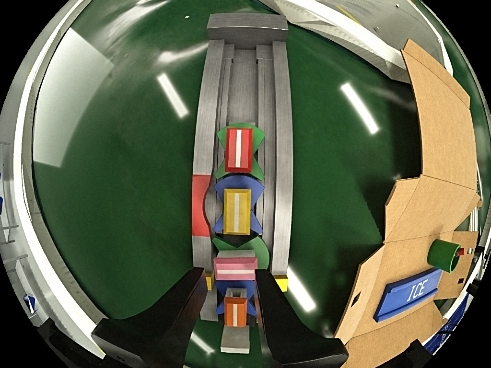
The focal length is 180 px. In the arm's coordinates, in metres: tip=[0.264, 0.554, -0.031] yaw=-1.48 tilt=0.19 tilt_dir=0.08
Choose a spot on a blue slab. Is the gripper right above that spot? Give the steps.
Blue slab: pixel (416, 284)
Where the gripper would land: (232, 266)
Error right in the image ~ 0.283 m
Error up in the image ~ -0.102 m
Image right, in the arm's axes = (cos(yaw), sin(yaw)) = (cos(-1.48), sin(-1.48)) = (0.091, -0.996)
Image up, in the arm's axes = (-sin(yaw), cos(yaw)) = (0.996, 0.091)
Move = error right * image right + error up * image up = 0.283 * (0.091, -0.996) + (-0.102) * (0.996, 0.091) = (-0.076, -0.291) m
Target = tip + move = (0.264, 0.554) + (-0.076, -0.291) = (0.188, 0.263) m
Distance to move = sqrt((-0.076)**2 + (-0.291)**2) = 0.301 m
Lined up (within 0.02 m)? 0.301 >= 0.02, so no
